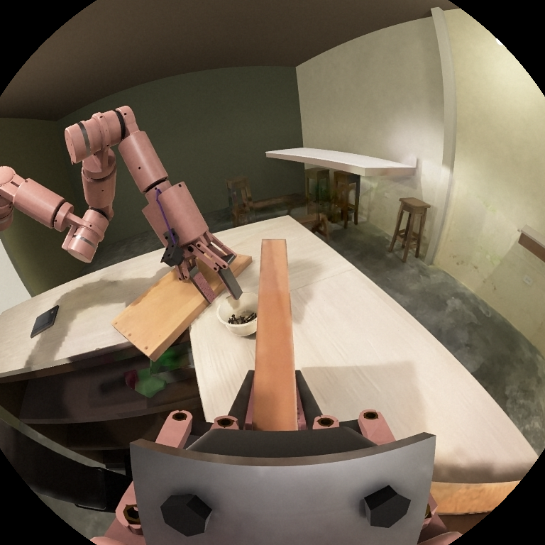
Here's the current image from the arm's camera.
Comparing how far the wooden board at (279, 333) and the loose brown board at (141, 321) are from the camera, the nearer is the wooden board.
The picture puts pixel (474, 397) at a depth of 9 in.
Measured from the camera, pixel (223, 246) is 13 in away.
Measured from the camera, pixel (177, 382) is 26 in away.
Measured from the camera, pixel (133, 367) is 28 in away.
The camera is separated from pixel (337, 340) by 15 in.
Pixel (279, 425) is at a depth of 3 in.
